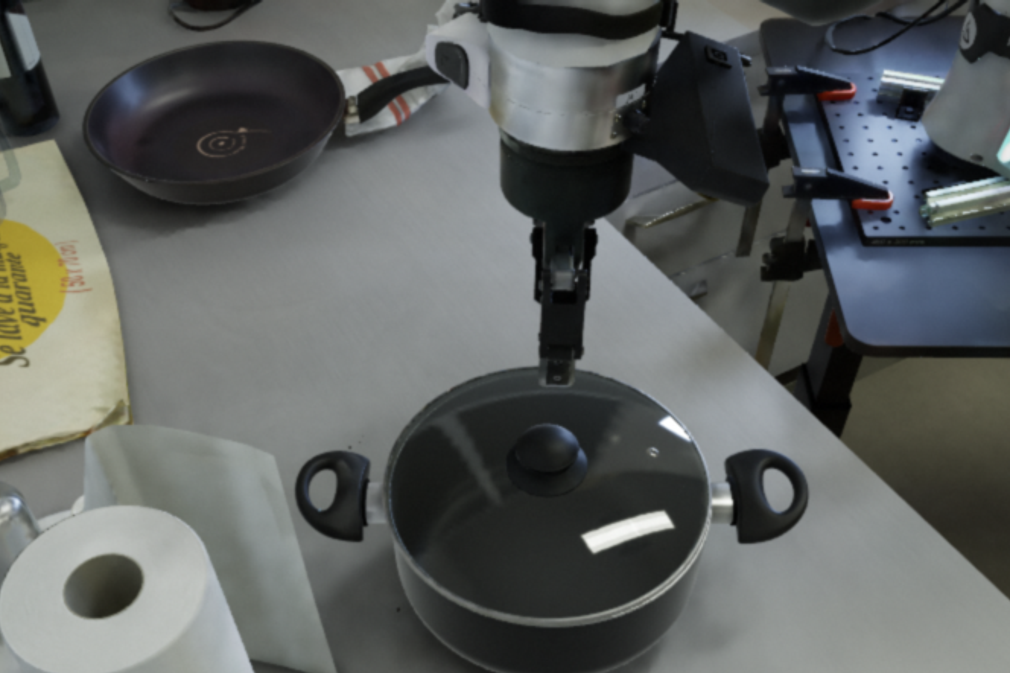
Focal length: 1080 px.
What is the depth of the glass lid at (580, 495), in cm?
80.5
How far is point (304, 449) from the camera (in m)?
1.001
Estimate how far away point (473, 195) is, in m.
1.251
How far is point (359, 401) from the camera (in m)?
1.039
